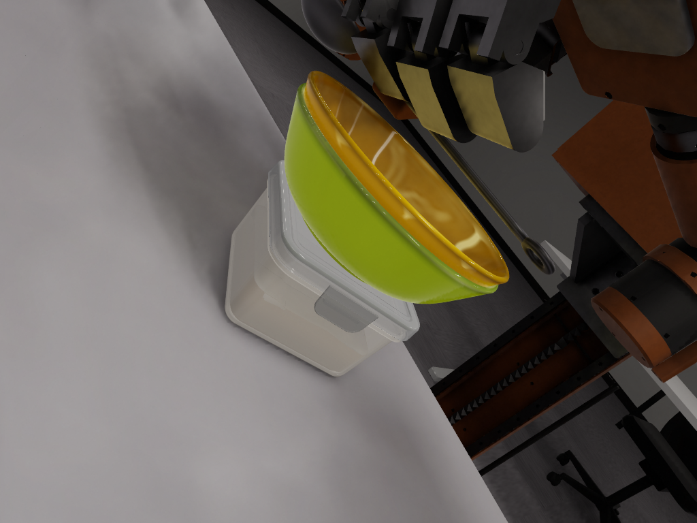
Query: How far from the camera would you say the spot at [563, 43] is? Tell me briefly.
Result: 31.8 cm or so.
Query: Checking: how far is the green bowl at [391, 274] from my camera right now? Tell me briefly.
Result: I'd say 23.9 cm.
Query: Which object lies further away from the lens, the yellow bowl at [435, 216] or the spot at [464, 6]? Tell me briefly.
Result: It would be the yellow bowl at [435, 216].
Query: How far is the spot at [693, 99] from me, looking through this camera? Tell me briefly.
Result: I'd say 26.8 cm.
